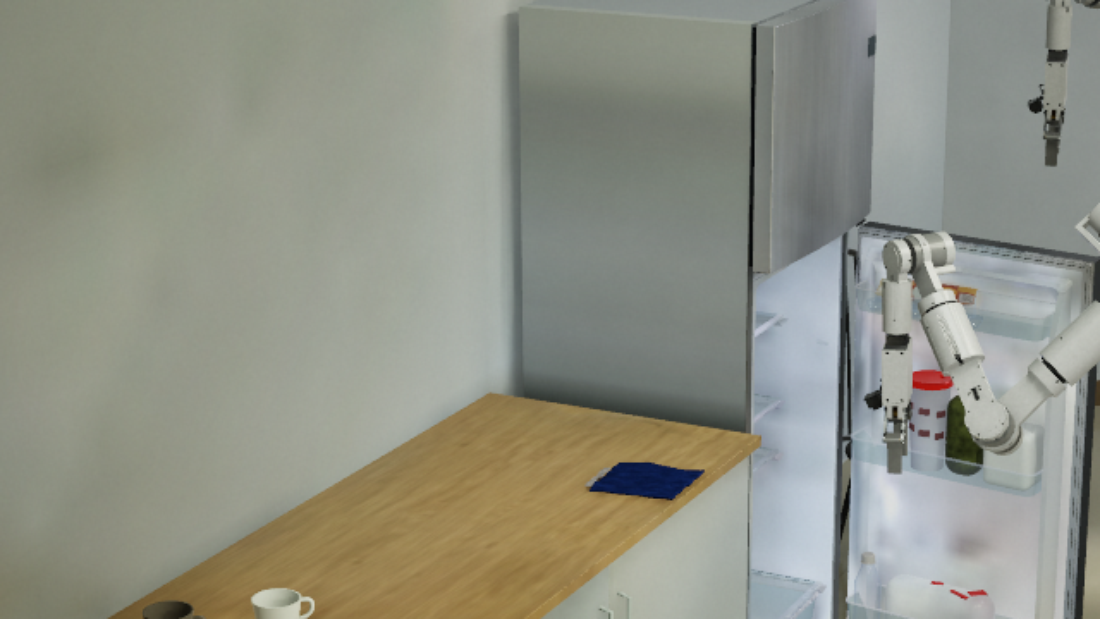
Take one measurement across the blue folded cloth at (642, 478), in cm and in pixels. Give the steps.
Physical span: about 17.8 cm
Edge pixels: (597, 474), (689, 484)
Apparent span = sqrt((689 - 597)^2 + (484 - 474)^2) = 93 px
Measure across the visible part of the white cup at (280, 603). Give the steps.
Physical span: about 10.2 cm
Edge pixels: (250, 603), (314, 603)
Apparent span = 314 - 250 = 64 px
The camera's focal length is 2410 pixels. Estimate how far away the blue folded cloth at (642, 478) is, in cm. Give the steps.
Distance = focal length * physical span / apparent span = 2410 * 17.8 / 93 = 461.3 cm
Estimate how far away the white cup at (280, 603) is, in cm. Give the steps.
Distance = focal length * physical span / apparent span = 2410 * 10.2 / 64 = 384.1 cm
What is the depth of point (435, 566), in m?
4.11
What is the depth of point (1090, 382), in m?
4.95
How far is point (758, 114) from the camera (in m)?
4.63
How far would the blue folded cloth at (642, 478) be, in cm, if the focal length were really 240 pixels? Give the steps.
Distance = focal length * physical span / apparent span = 240 * 17.8 / 93 = 45.9 cm
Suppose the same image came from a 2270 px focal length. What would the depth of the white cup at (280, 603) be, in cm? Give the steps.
Distance = focal length * physical span / apparent span = 2270 * 10.2 / 64 = 361.8 cm
